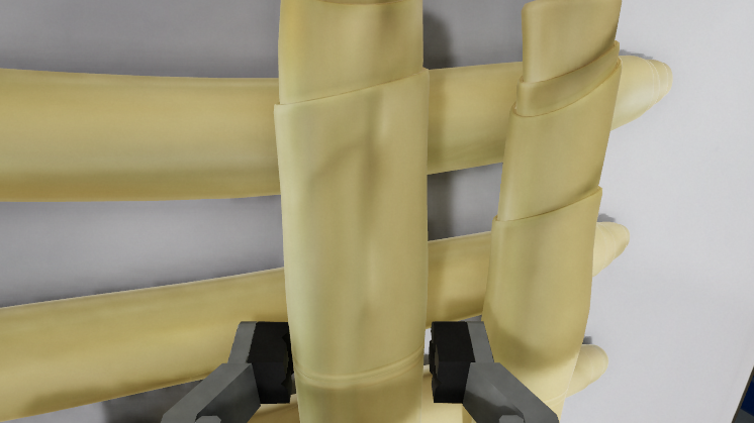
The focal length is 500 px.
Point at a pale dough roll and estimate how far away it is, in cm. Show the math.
Location: (579, 119)
Edge pixels: (499, 195), (599, 209)
Apparent size = sqrt((599 - 499)**2 + (209 - 195)**2) = 101 px
True size ~ 3.0 cm
Distance from the camera = focal length * true size / apparent size = 500 * 3.0 / 101 = 14.9 cm
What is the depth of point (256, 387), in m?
0.14
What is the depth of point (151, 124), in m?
0.12
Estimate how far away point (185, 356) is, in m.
0.15
